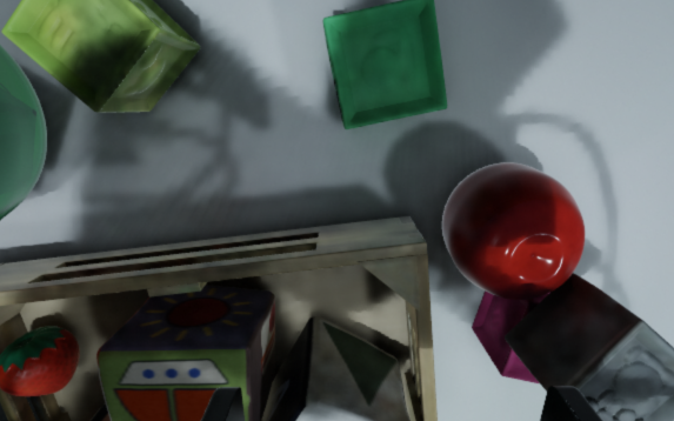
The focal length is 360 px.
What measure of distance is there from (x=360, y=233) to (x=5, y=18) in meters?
0.252

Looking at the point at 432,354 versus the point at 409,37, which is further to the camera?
the point at 432,354

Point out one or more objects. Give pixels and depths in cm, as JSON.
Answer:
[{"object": "light green block", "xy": [133, 55], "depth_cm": 18.0}, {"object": "round red fruit", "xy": [516, 255], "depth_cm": 18.4}]

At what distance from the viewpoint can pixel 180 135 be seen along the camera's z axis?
0.243m

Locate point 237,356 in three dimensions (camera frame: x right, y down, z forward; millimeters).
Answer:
(-53, 78, 194)

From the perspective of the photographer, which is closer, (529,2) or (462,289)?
(529,2)

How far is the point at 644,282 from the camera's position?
0.879 feet

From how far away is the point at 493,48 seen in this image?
8.90 inches

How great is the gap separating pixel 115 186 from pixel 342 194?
0.155 metres

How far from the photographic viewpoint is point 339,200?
9.99 inches

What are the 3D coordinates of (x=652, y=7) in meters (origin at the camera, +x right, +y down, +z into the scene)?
(0.194, -0.125, 0.218)

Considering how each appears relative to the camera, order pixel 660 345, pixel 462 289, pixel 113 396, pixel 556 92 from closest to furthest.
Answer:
pixel 660 345 → pixel 113 396 → pixel 556 92 → pixel 462 289

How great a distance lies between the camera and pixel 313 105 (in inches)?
9.32

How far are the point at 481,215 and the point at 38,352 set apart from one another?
0.292m

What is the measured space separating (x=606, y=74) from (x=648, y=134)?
5.3 centimetres

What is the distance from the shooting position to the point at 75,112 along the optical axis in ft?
0.788

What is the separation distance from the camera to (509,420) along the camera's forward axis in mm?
304

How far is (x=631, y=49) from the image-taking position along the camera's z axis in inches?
8.85
